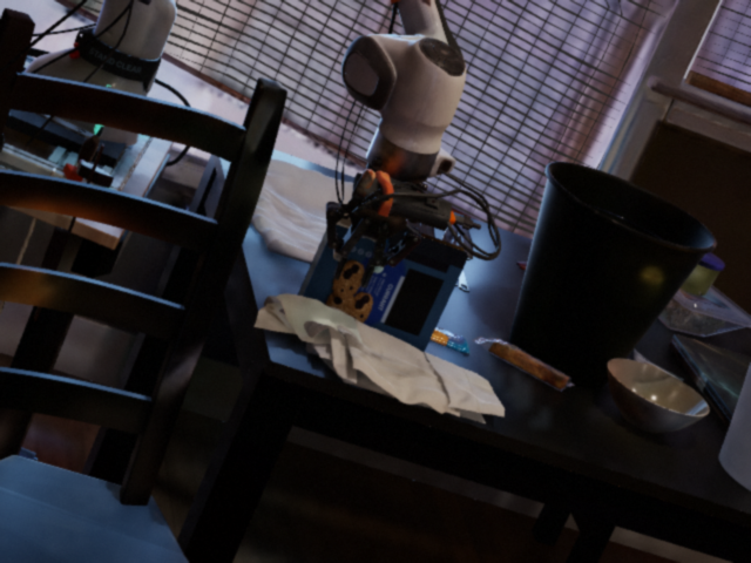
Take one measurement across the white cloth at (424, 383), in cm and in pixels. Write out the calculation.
Actual size ≈ 28.2 cm
Edge pixels: (305, 330), (494, 415)
Size in the image = √((494 - 305)² + (415 - 330)²) = 207 px
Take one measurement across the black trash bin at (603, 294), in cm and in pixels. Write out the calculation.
Actual size ≈ 22.1 cm
Edge pixels: (534, 236), (658, 316)
Size in the image = √((658 - 534)² + (316 - 236)²) = 148 px
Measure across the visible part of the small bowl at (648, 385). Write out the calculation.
Actual size ≈ 14.2 cm
Edge pixels: (608, 378), (695, 422)
Size in the image = √((695 - 608)² + (422 - 378)²) = 97 px
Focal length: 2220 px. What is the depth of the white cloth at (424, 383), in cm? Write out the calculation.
Depth = focal length × actual size / size in the image = 2220 × 28.2 / 207 = 302.4 cm
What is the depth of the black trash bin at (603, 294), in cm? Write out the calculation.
Depth = focal length × actual size / size in the image = 2220 × 22.1 / 148 = 331.5 cm
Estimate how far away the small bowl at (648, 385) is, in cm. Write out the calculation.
Depth = focal length × actual size / size in the image = 2220 × 14.2 / 97 = 325.0 cm
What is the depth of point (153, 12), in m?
3.310
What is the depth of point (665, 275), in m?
3.249
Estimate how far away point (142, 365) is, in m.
3.869
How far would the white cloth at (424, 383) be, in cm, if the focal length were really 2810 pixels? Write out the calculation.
Depth = focal length × actual size / size in the image = 2810 × 28.2 / 207 = 382.8 cm
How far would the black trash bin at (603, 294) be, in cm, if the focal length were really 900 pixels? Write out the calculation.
Depth = focal length × actual size / size in the image = 900 × 22.1 / 148 = 134.4 cm
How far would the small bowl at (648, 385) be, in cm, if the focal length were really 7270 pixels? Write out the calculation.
Depth = focal length × actual size / size in the image = 7270 × 14.2 / 97 = 1064.3 cm
